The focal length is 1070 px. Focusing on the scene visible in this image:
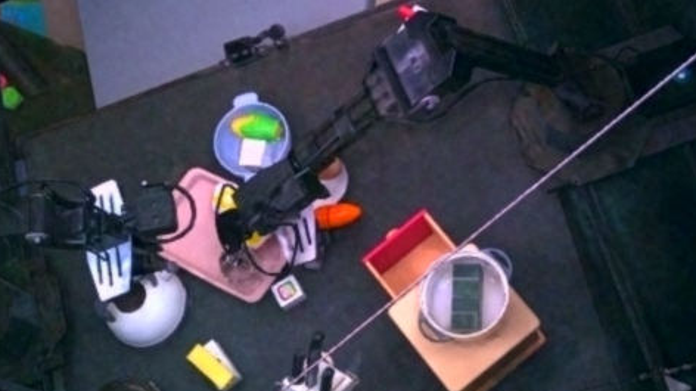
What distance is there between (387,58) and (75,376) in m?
0.731

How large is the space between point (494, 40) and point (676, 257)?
0.440 metres

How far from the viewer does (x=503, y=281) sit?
53.87 inches

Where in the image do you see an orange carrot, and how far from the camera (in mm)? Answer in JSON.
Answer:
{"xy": [335, 211], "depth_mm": 1597}

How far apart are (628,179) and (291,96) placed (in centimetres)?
54.9

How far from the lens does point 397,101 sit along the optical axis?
4.100 feet

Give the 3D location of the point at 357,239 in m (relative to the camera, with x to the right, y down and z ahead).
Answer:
(0.015, 0.067, 1.611)

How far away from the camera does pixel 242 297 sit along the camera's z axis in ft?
5.285

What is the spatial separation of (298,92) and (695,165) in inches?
24.67

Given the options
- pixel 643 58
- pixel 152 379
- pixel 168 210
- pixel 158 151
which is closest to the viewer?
pixel 168 210

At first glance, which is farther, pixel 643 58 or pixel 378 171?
pixel 378 171

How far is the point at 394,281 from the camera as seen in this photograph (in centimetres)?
155.7

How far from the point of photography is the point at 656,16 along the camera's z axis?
1.600m

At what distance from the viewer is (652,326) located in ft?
4.793

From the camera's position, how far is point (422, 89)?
122.5 cm

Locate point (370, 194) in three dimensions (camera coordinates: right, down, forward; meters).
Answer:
(0.035, -0.002, 1.630)

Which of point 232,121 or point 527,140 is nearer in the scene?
point 527,140

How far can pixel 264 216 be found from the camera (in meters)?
1.391
